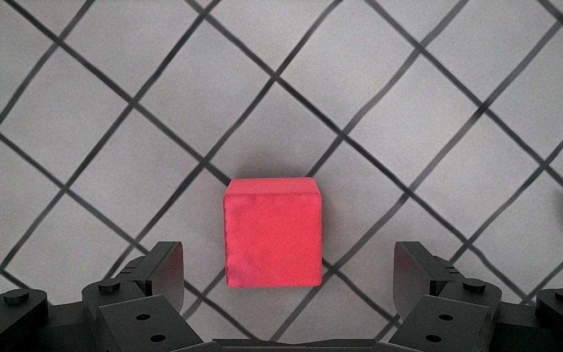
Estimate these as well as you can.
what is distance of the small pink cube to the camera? roughly 17.9 cm
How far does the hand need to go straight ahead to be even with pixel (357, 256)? roughly 5.9 cm
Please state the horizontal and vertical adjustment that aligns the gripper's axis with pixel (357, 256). 3.1 cm to the right / 1.5 cm down
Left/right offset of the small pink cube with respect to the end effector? 0.7 cm to the left
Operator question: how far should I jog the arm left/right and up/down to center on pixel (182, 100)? 4.4 cm to the left / 5.4 cm up
